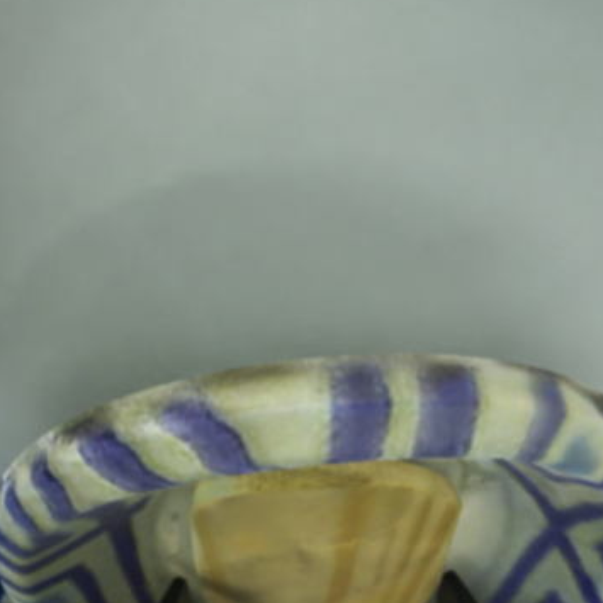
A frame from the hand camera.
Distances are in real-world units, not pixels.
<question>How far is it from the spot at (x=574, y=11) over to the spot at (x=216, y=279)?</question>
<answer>4 in</answer>
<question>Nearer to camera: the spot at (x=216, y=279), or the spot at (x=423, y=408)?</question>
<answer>the spot at (x=423, y=408)</answer>
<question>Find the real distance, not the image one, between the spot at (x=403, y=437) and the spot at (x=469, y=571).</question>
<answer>4 in</answer>
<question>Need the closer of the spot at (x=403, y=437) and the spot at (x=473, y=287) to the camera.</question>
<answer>the spot at (x=403, y=437)</answer>
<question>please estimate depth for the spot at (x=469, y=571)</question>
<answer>4 in</answer>
